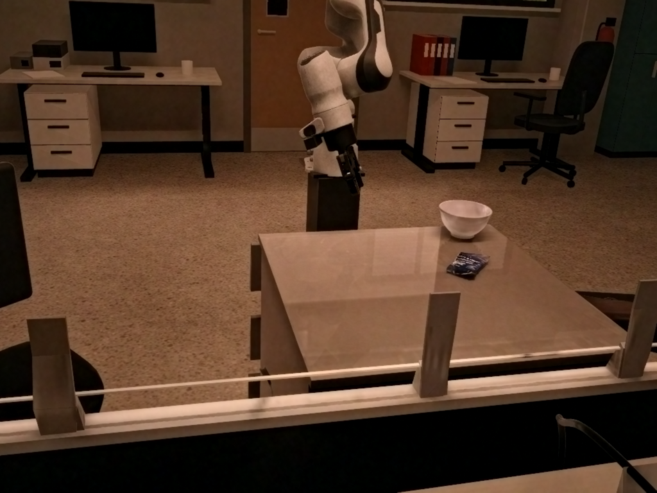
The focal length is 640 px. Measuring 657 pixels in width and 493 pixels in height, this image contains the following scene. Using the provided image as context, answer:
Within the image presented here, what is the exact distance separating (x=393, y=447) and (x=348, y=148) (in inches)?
30.32

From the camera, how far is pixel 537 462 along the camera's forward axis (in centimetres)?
110.0

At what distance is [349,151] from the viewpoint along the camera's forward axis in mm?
1542

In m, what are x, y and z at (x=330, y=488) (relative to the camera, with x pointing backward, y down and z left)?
(-1.020, 0.386, -0.003)

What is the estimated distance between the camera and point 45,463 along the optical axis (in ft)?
2.913

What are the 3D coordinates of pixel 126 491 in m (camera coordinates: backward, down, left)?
(-0.936, 0.358, 0.295)

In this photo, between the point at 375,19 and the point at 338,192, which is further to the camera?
the point at 338,192

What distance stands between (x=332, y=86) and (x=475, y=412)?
809mm

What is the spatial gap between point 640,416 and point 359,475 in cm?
50.5

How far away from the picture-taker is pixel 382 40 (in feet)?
4.946

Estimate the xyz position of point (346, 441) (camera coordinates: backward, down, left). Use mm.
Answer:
(-990, 302, -27)

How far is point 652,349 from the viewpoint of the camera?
1.610 meters

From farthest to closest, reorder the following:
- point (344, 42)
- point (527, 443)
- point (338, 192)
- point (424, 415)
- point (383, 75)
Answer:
point (338, 192) → point (344, 42) → point (383, 75) → point (527, 443) → point (424, 415)

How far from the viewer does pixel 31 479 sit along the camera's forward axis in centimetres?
89.3

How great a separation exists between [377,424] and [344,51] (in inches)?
49.87

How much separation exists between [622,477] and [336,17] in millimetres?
1465

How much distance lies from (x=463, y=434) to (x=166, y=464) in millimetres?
467

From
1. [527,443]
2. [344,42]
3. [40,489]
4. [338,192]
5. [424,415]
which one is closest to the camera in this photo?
[40,489]

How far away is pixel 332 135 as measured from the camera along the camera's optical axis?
1505 millimetres

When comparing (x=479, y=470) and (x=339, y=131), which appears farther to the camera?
(x=339, y=131)

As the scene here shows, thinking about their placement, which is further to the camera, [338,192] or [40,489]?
[338,192]

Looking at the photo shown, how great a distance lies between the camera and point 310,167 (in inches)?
82.07

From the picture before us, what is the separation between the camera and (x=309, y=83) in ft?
4.843
